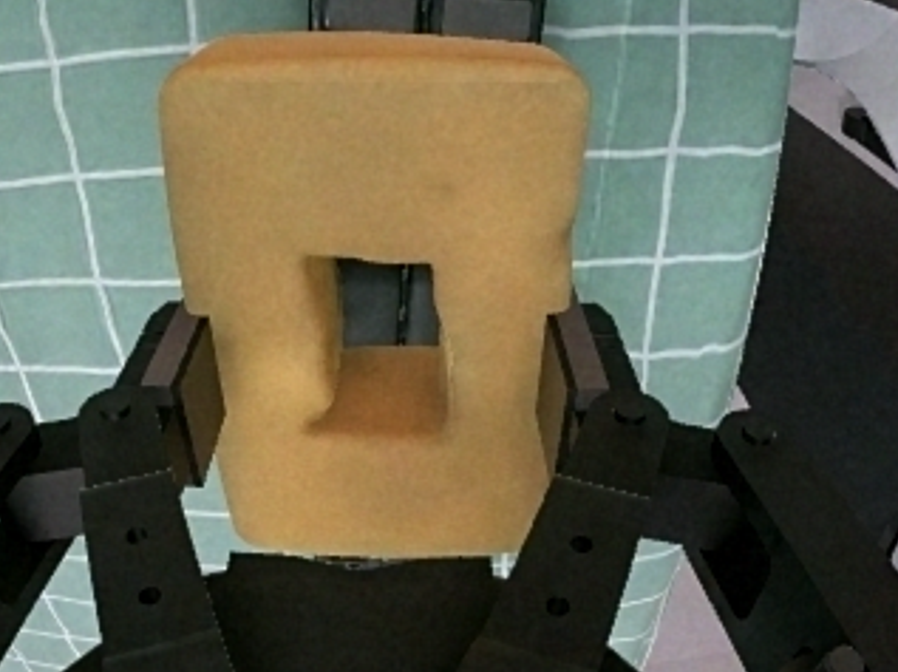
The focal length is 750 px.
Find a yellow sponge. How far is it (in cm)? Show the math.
Pixel: (417, 423)
Edges: (181, 285), (569, 304)
Size in pixels = √((569 − 181)² + (304 − 285)²) = 388 px
Actual size ≈ 6.7 cm
Distance = focal length × actual size / size in pixels = 750 × 6.7 / 388 = 13.0 cm
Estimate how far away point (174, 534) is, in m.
0.076
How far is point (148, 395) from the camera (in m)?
0.105
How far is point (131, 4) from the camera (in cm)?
19.8
